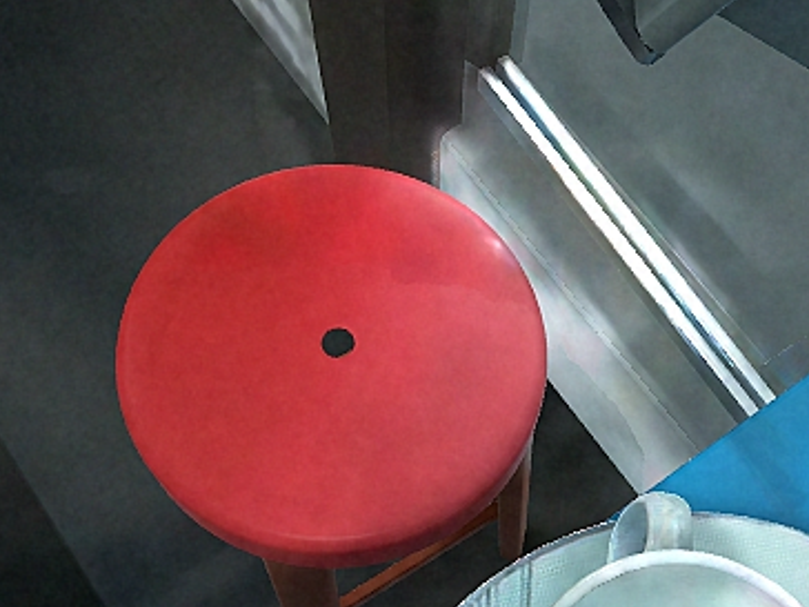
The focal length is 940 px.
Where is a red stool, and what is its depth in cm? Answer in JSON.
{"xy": [261, 310], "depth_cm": 62.2}
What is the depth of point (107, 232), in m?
1.10
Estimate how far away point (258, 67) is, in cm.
120.7
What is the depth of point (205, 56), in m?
1.20
